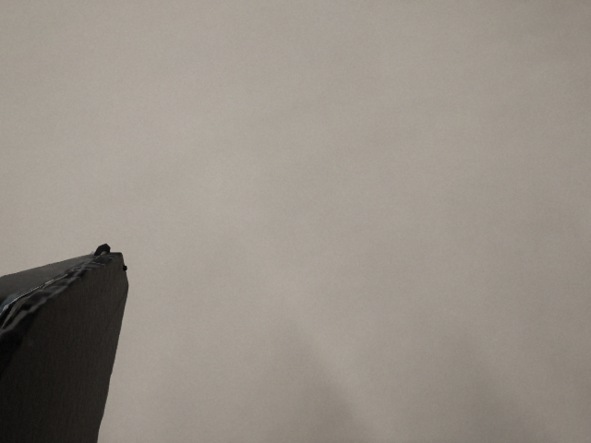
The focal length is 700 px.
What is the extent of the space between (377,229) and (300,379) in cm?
4.0

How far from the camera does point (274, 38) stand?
210mm

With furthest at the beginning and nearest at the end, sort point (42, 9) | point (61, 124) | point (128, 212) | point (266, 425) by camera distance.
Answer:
point (42, 9) > point (61, 124) > point (128, 212) > point (266, 425)

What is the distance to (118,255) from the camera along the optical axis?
0.104 meters

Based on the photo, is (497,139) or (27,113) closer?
(497,139)

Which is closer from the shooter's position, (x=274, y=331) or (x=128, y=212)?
(x=274, y=331)

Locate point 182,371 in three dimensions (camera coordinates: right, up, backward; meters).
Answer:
(-0.026, -0.035, -0.165)

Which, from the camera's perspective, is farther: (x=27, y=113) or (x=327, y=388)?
(x=27, y=113)

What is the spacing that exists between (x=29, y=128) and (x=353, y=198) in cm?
10.9

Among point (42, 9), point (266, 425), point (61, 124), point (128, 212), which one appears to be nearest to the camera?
point (266, 425)

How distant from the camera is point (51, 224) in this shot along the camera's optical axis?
198 millimetres

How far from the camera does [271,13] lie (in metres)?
0.215

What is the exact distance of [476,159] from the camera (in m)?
0.171

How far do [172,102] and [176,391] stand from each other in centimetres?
8.8

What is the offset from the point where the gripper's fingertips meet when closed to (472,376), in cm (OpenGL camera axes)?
(2.3, -2.3, -4.0)

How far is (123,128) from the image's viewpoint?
209 mm

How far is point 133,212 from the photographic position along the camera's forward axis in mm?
192

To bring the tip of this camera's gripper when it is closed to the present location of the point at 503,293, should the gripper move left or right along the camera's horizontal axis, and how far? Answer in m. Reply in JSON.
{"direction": "right", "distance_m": 0.032}

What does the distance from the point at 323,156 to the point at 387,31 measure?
0.044m

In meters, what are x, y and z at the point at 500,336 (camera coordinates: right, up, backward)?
(0.044, -0.024, -0.149)

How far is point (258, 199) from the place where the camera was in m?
0.183

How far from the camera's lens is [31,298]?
0.079m

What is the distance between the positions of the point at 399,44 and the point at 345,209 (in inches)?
2.11

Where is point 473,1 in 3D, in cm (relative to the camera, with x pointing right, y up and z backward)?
(5.0, 6.2, -19.6)

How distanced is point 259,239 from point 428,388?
0.056 meters

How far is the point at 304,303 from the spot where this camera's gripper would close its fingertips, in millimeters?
61

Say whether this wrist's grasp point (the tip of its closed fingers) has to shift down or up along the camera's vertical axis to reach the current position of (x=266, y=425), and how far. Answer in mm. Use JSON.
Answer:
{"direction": "down", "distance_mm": 35}
